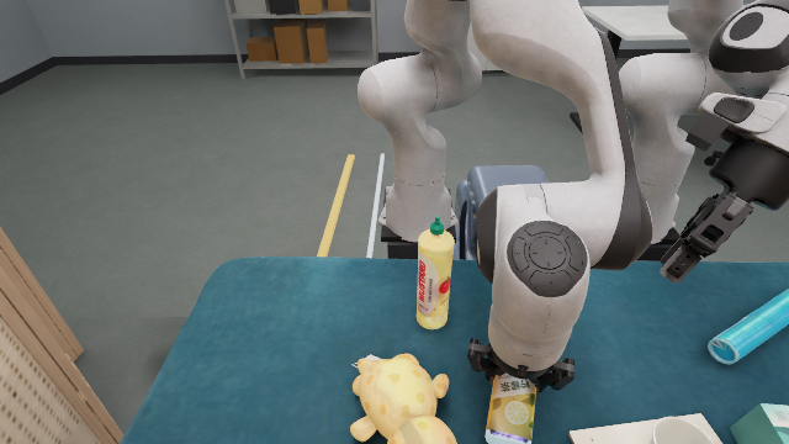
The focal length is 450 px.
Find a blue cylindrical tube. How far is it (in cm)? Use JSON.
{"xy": [750, 334], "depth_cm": 74.1}
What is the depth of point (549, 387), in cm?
71.6
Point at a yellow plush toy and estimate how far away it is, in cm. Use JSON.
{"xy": [397, 386], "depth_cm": 61.6}
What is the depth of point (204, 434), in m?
0.661
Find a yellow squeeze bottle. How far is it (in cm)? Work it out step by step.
Pixel: (440, 267)
Edge pixels: (418, 278), (449, 279)
Apparent span = sqrt((449 - 418)^2 + (279 - 278)^2) = 31 px
Physical span ≈ 5.3 cm
Distance from the camera = focal length * physical span / apparent span = 450 * 5.3 / 31 = 76.9 cm
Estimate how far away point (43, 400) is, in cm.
105.6
